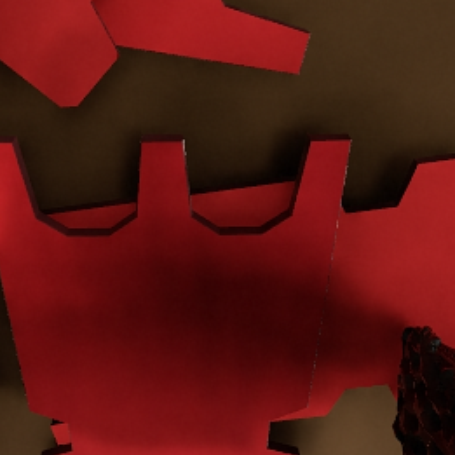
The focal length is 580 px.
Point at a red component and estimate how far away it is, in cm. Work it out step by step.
Position in the image: (187, 335)
Edges: (8, 313), (323, 310)
Apparent span = sqrt((323 - 8)^2 + (313 - 310)^2) = 315 px
Actual span: about 5.0 cm
Distance = focal length * actual span / apparent span = 580 * 5.0 / 315 = 9.2 cm
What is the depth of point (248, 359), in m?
0.098
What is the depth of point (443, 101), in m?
0.082
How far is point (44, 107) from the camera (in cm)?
7.9
